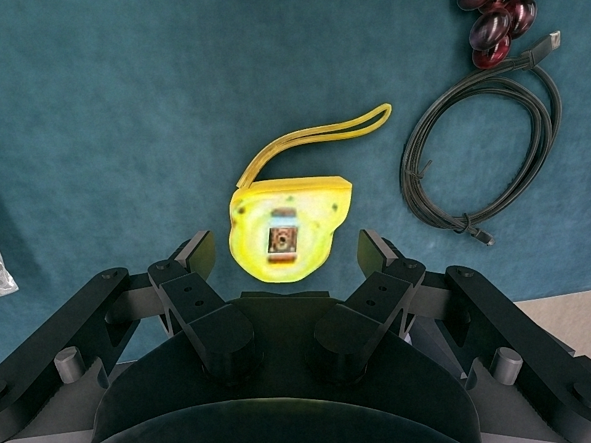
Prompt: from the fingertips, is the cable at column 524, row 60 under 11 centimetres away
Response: no

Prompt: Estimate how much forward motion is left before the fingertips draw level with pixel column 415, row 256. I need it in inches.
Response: 2.1 inches

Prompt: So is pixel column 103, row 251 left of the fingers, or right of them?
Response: left

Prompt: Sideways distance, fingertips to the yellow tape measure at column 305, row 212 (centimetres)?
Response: right 1.2 centimetres

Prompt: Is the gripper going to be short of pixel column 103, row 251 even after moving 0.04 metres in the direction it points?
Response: no

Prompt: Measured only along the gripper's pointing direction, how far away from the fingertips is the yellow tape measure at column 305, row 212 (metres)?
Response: 0.005 metres

